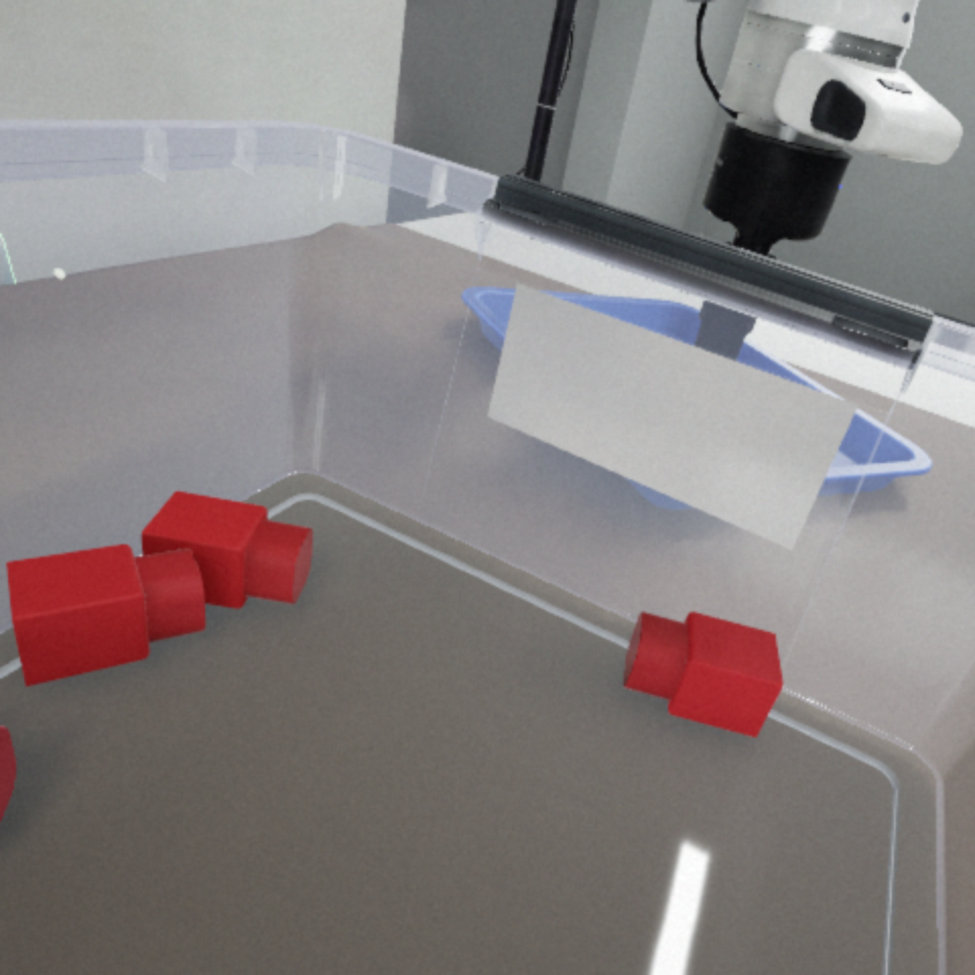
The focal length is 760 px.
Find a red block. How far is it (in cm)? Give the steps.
Pixel: (697, 667)
Endpoints: (627, 648), (781, 689)
Size in the image = sqrt((781 - 627)**2 + (689 - 648)**2) = 159 px
True size ~ 6.3 cm
Depth = focal length * true size / size in the image = 760 * 6.3 / 159 = 30.1 cm
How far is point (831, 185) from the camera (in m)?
0.425
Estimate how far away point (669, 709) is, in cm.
31.1
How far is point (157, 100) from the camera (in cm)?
123.0
